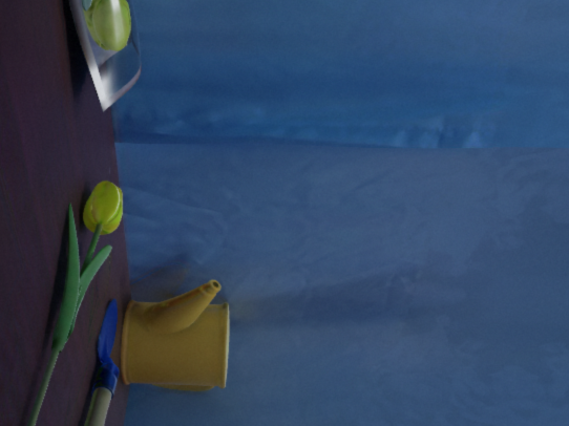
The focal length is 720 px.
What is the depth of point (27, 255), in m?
0.440
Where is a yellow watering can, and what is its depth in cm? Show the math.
Pixel: (173, 331)
Edge pixels: (121, 335), (228, 335)
Apparent size = 228 - 121 = 107 px
Physical size ≈ 11.9 cm
Depth = focal length × physical size / apparent size = 720 × 11.9 / 107 = 80.1 cm
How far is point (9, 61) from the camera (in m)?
0.394
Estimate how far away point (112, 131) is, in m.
0.704
